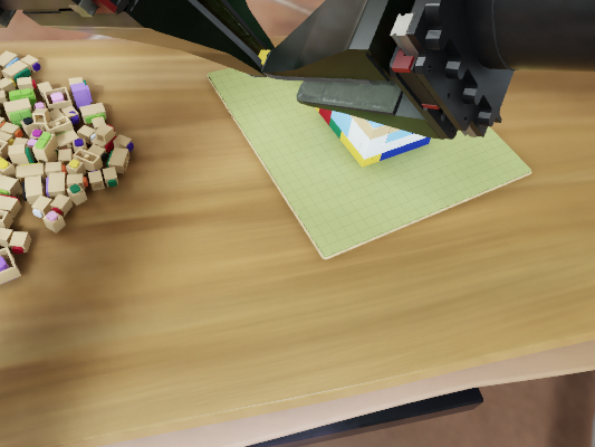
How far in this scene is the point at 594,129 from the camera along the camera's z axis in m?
0.45

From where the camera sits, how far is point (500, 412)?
0.79 metres

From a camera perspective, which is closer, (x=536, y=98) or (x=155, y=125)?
(x=155, y=125)

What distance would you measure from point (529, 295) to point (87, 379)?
10.79 inches

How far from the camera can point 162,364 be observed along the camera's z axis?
0.29 m

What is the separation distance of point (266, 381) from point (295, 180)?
14.5 centimetres

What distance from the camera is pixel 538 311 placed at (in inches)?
13.23

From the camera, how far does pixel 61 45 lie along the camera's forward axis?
435 mm

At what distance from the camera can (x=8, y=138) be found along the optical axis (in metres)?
0.36

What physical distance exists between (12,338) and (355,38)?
23.8 centimetres

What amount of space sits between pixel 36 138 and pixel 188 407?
211 mm

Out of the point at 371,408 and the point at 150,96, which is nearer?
the point at 371,408

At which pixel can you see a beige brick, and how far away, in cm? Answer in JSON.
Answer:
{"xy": [31, 191], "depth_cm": 33.7}

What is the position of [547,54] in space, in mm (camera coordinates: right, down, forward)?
(91, -62, 187)

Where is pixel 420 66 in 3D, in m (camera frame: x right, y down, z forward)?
(0.045, -0.058, 0.192)

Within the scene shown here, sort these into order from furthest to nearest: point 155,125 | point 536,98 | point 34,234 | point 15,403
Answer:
point 536,98 > point 155,125 > point 34,234 > point 15,403

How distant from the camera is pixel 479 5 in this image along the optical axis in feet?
0.63

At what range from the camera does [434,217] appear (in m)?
0.37
